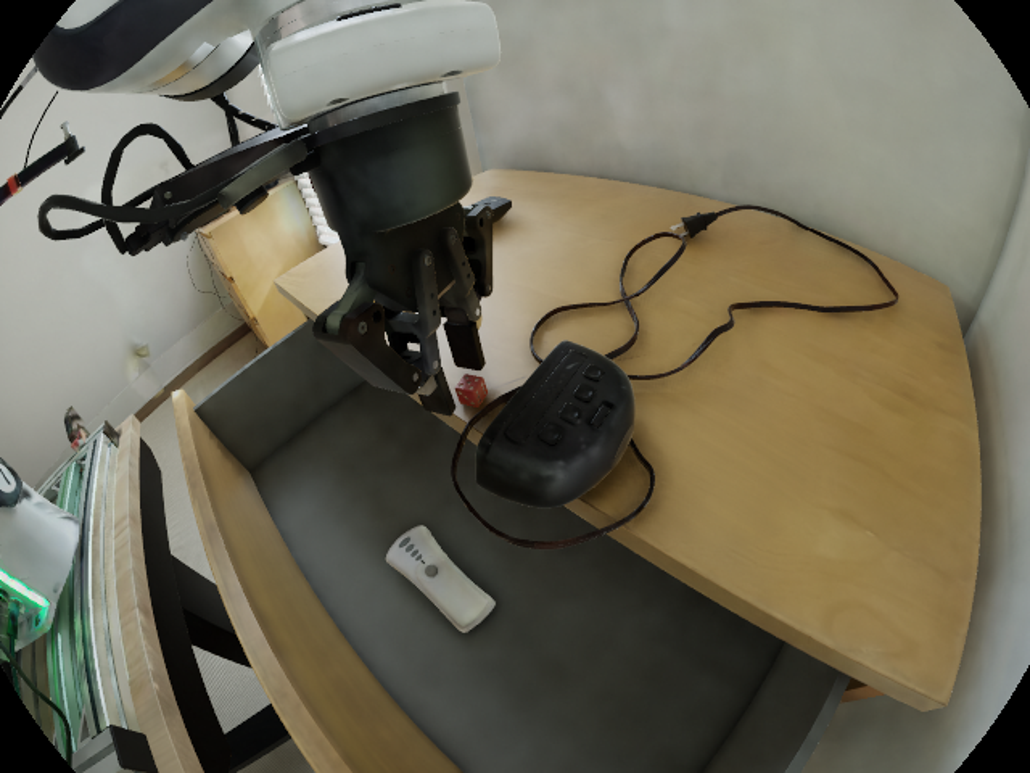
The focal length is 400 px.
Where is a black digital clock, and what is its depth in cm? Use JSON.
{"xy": [539, 453], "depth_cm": 18.4}
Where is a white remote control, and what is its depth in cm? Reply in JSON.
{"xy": [422, 572], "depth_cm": 38.4}
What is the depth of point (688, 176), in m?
0.513
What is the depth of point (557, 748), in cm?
26.2
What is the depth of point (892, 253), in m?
0.350
